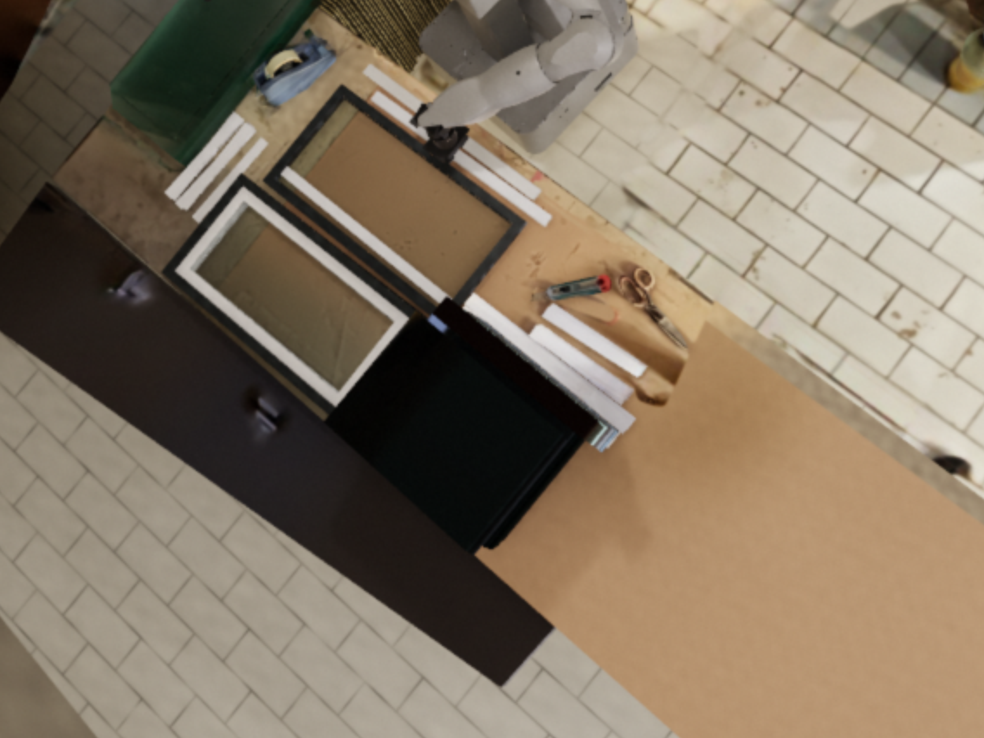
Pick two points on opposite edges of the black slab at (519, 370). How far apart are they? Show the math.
True span: about 41.0 cm
Endpoints: (440, 304), (590, 429)
Span in the image = sqrt((590 - 440)^2 + (429 - 304)^2) = 195 px
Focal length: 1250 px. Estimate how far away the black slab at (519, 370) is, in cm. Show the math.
Depth = focal length * true span / span in the image = 1250 * 41.0 / 195 = 262.8 cm
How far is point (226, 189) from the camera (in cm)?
317.9
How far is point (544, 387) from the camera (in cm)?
252.7
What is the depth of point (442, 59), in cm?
384.7
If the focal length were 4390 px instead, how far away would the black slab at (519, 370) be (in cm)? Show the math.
Depth = focal length * true span / span in the image = 4390 * 41.0 / 195 = 923.0 cm
